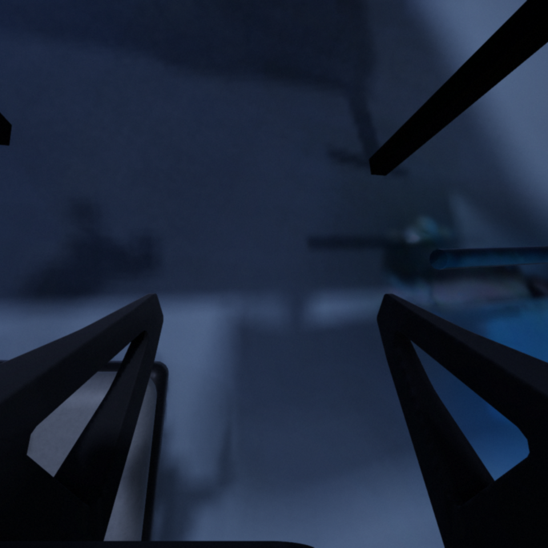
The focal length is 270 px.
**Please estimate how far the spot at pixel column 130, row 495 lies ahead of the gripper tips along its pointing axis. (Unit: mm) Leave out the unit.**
38

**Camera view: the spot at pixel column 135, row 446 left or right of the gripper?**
left

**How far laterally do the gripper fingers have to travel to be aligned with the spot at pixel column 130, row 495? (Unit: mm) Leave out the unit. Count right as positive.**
-179

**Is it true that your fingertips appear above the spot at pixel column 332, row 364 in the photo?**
yes

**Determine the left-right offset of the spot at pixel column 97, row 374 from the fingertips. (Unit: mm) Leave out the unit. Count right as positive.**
-246

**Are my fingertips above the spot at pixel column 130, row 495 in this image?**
yes

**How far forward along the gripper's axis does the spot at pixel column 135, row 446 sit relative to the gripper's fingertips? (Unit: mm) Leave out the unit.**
80

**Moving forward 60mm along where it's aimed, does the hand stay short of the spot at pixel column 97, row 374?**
yes

